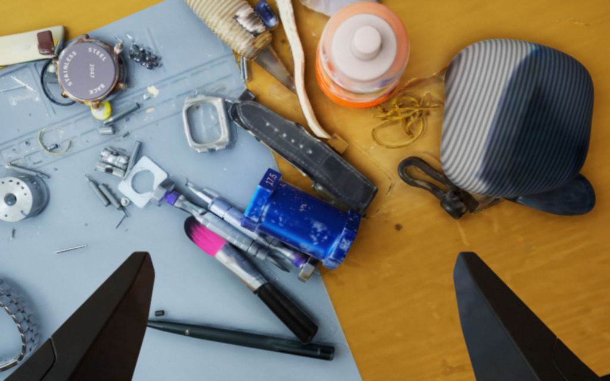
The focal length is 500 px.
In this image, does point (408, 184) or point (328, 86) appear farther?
point (408, 184)

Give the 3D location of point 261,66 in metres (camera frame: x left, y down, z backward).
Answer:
(0.030, -0.085, -0.344)

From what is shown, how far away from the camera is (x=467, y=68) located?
1.038ft

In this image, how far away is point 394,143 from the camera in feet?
1.161

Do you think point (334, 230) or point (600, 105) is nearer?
point (334, 230)

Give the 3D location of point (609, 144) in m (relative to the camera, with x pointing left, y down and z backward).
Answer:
(-0.210, -0.032, -0.348)

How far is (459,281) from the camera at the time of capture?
140 mm

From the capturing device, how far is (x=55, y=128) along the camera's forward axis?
0.362 metres

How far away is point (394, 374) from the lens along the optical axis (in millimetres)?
368

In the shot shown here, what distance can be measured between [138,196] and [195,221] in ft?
0.151

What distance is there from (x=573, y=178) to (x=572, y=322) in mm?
106

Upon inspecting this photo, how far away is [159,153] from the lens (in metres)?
0.360

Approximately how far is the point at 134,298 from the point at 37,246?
0.285m

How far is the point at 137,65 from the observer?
1.167ft

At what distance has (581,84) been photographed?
310 millimetres

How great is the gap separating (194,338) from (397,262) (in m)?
0.159
